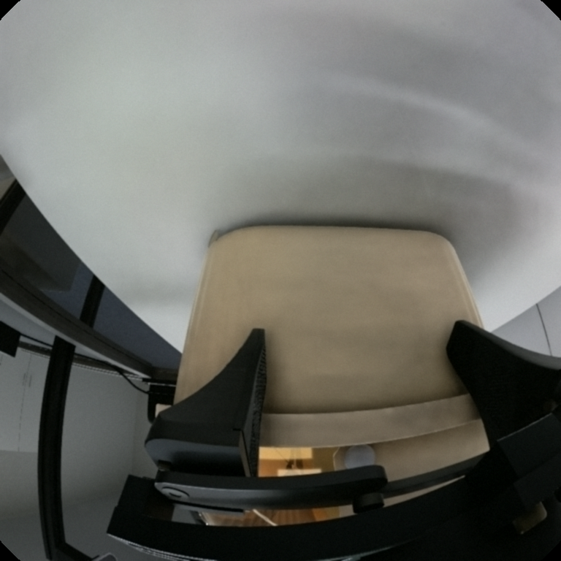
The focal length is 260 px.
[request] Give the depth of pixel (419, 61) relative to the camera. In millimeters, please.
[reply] 78 millimetres
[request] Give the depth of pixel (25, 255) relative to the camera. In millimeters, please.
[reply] 371 millimetres
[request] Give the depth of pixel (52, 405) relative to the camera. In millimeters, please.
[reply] 263 millimetres
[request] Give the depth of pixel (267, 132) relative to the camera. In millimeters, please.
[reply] 120 millimetres
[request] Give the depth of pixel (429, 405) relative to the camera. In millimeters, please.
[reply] 100 millimetres
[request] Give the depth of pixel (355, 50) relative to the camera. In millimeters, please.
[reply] 79 millimetres
